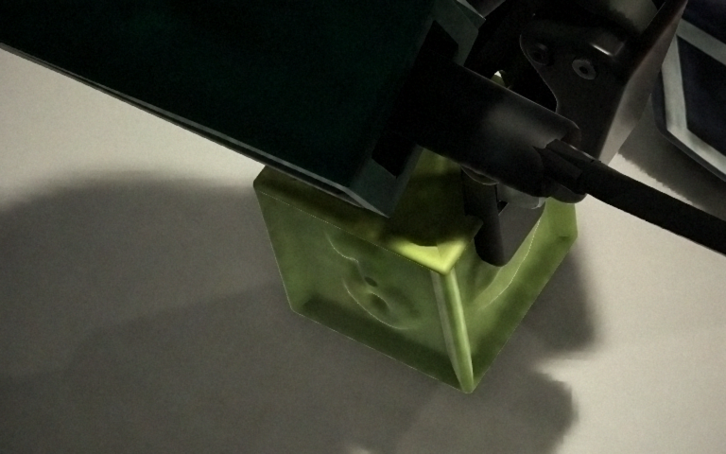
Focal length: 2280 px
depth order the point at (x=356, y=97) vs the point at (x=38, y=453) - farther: the point at (x=38, y=453)
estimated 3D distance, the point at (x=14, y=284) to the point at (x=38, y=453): 6 cm
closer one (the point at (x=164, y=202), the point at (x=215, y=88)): the point at (x=215, y=88)
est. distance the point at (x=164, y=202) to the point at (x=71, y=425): 8 cm
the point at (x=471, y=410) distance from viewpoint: 59 cm
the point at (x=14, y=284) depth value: 64 cm
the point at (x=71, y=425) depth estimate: 61 cm
